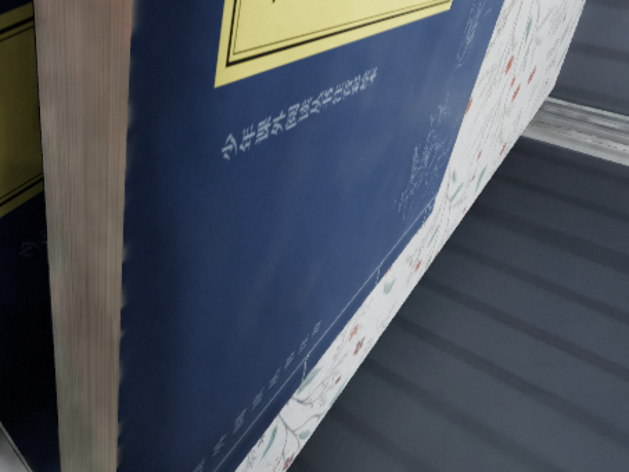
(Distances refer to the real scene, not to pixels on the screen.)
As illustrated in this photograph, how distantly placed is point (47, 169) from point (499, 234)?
24.56 inches

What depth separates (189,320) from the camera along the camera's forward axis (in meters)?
0.065

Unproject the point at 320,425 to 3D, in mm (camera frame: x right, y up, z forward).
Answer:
(-5, -164, 494)

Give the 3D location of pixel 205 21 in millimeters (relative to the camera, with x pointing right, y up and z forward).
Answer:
(-10, 19, 44)

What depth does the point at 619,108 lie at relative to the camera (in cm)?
70.6

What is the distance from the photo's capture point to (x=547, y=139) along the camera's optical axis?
0.732m

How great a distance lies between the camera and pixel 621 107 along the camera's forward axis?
704mm

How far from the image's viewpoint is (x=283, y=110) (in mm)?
67

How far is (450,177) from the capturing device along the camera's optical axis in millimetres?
430

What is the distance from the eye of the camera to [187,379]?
2.82 inches

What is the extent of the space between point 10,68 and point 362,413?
1.595ft

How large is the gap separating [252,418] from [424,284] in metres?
0.496

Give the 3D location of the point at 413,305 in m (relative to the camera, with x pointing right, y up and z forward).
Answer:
(0.084, -0.065, 0.576)

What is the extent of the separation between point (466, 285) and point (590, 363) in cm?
11.1

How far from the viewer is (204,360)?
74 millimetres

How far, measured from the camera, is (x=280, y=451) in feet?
1.180

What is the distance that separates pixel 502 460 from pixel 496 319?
131 millimetres
